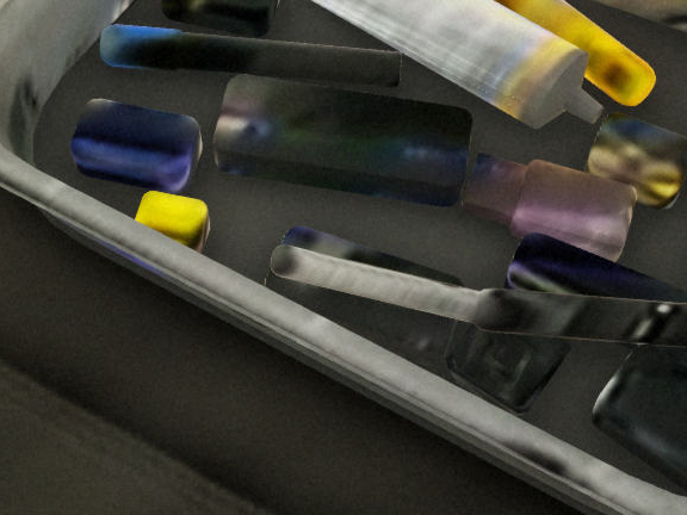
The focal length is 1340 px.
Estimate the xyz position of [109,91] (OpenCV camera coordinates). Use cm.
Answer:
(-4.9, -3.4, 27.9)

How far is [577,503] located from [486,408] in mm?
35

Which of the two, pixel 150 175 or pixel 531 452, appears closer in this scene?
pixel 531 452

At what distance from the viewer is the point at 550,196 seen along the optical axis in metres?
0.259

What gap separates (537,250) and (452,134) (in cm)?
3.0

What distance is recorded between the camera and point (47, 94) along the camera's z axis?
0.907ft

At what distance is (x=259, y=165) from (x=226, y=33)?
1.47 inches

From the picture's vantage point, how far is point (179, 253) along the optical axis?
23.1 cm

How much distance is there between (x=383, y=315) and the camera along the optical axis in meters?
0.247

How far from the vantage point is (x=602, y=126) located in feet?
0.875

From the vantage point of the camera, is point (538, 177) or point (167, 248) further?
point (538, 177)

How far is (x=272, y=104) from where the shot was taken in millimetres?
267

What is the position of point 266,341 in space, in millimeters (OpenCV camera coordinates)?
(-15, 16, 255)

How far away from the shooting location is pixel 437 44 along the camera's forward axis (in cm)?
27.4

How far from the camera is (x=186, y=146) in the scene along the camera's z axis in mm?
263

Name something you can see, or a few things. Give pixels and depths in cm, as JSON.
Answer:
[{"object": "dark blue rounded block", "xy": [149, 153], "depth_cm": 26.2}, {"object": "purple block", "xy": [602, 230], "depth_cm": 25.5}, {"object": "dark cylinder", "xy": [273, 134], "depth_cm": 26.4}, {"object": "white tube", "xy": [483, 50], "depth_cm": 26.9}, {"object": "black rounded block", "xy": [653, 419], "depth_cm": 23.8}, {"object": "small rounded block", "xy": [630, 160], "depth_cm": 26.3}]
